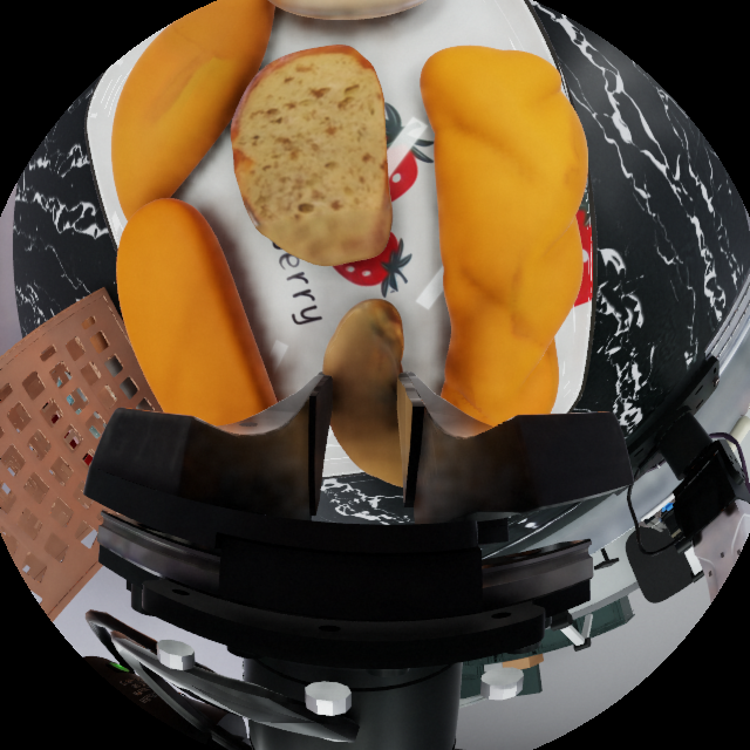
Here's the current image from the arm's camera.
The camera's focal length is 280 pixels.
Is the braided long bread near <481, 175> found on the right side of the jaws from the camera's view? Answer yes or no.
Yes.
Along the approach direction, how far is the braided long bread near <481, 175> past the fingertips?
Around 0.027 m.
By how much, and which way, is the bread slice near <327, 155> off to the side of the gripper?
Left 0.015 m.
Estimate the camera's range to the bread slice near <327, 155>.
Around 0.087 m.
